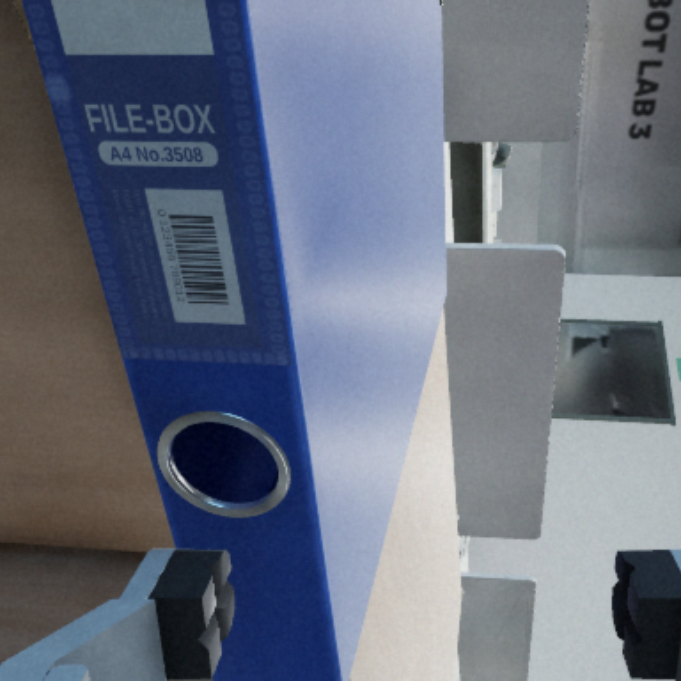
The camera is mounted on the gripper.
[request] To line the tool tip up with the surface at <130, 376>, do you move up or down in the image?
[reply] Up.
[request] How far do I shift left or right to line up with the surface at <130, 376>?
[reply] Roughly 5.8 cm left.
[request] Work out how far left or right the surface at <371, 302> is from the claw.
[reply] 1.5 cm left to line up with the surface at <371, 302>.
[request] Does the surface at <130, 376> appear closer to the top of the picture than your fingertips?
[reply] Yes.
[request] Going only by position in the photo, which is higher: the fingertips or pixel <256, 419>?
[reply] Pixel <256, 419> is higher in the photo.
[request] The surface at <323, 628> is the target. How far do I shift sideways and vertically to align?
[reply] Needs 2.5 cm left and 3.2 cm down to point at the surface at <323, 628>.
